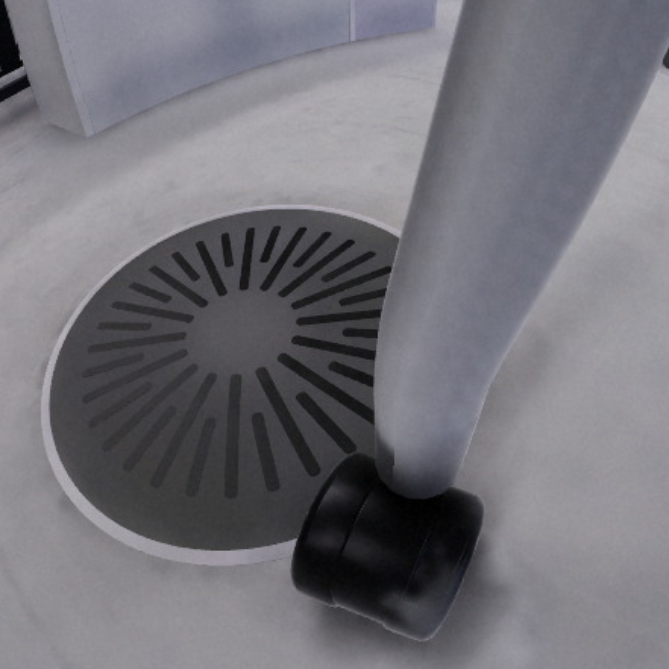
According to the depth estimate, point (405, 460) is 0.096m from the camera.
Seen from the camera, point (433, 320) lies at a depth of 0.064m.
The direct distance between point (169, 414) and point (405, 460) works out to 0.137m.
